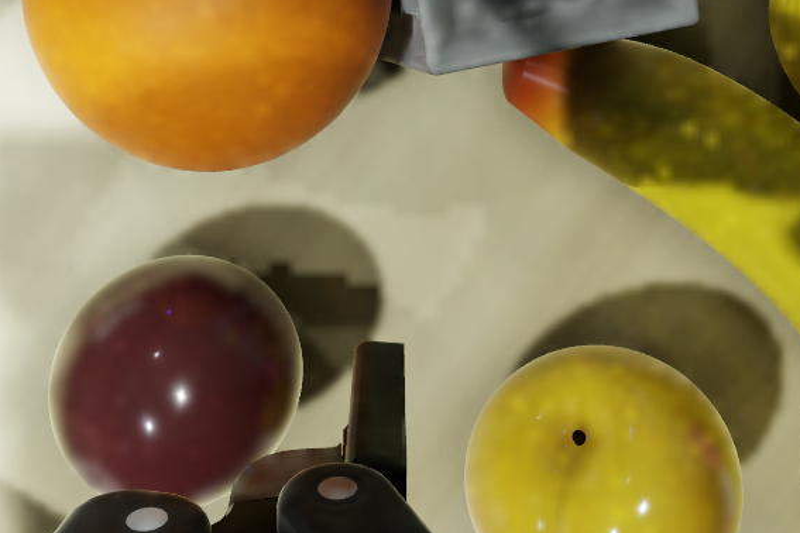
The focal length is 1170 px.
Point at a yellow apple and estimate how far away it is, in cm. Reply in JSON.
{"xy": [583, 516], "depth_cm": 23.7}
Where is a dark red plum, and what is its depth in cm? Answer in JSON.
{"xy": [138, 406], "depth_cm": 22.5}
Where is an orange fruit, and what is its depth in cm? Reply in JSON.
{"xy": [206, 23], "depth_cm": 19.8}
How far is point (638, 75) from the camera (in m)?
0.255
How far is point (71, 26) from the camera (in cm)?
20.4
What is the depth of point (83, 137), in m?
0.265
